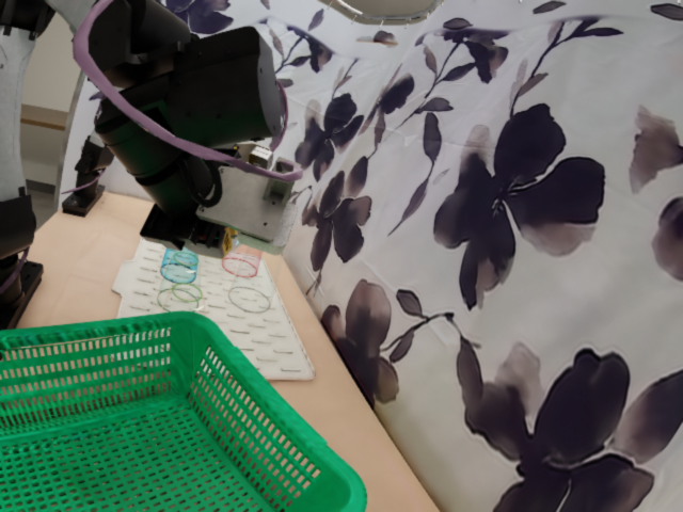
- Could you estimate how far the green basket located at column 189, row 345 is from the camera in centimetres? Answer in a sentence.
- I'd say 30.9 cm.
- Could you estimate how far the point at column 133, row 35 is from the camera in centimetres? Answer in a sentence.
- I'd say 12.6 cm.
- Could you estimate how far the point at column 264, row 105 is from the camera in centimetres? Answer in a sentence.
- I'd say 15.5 cm.
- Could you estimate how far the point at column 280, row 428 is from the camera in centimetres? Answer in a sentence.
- I'd say 24.2 cm.
